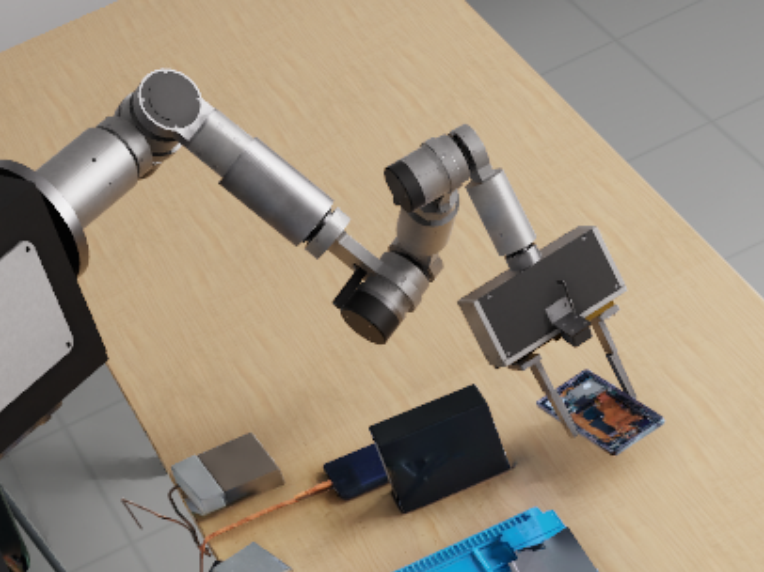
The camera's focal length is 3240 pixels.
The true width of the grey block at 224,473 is 0.1 m.
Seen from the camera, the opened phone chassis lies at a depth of 3.4 m.
